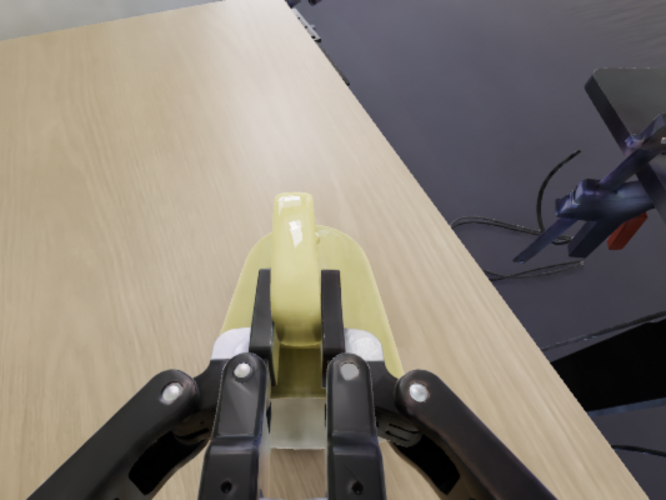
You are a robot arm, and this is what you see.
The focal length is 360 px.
[INFO] 3D dist the spot at x=318, y=115 to the spot at x=400, y=245: 17 centimeters
[INFO] the spot at x=20, y=68 depth value: 39 centimeters
[INFO] range the spot at x=43, y=150 to the spot at x=500, y=368: 44 centimeters
[INFO] the spot at x=400, y=245 camera distance: 30 centimeters
[INFO] depth order the spot at x=477, y=203 vs the spot at x=318, y=115 - farther: the spot at x=477, y=203
